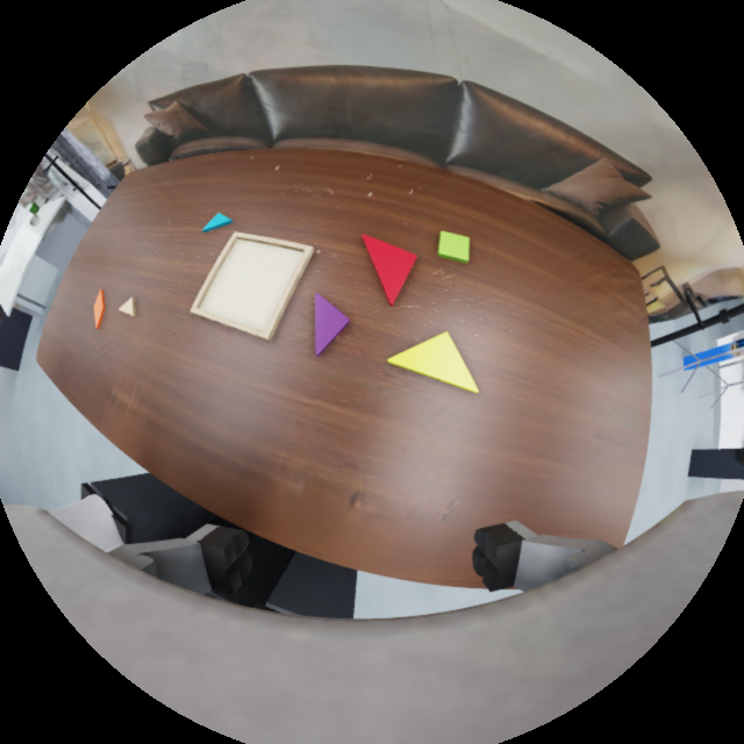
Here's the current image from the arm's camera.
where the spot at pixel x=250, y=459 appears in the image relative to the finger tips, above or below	above
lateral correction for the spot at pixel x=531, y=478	right by 10in
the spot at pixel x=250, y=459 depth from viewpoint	13in
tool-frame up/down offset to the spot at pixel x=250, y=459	down by 1in
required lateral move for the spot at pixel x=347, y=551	left
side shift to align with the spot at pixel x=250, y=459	left by 6in
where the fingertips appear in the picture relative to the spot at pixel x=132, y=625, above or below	above
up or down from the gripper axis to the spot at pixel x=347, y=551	down
